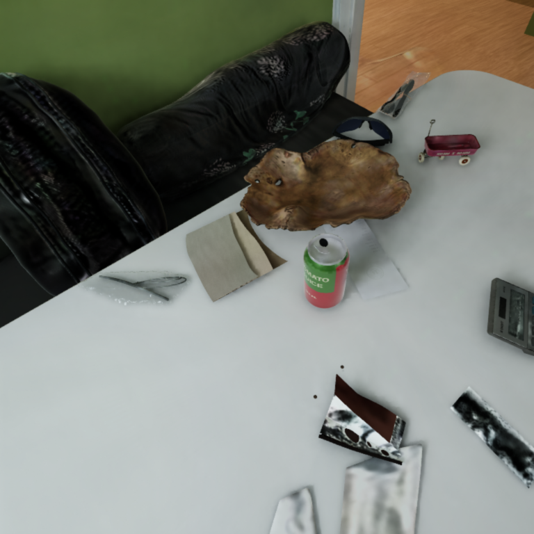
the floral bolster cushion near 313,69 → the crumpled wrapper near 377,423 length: 112.0 centimetres
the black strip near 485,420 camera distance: 46.1 centimetres
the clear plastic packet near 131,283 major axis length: 19.1 centimetres
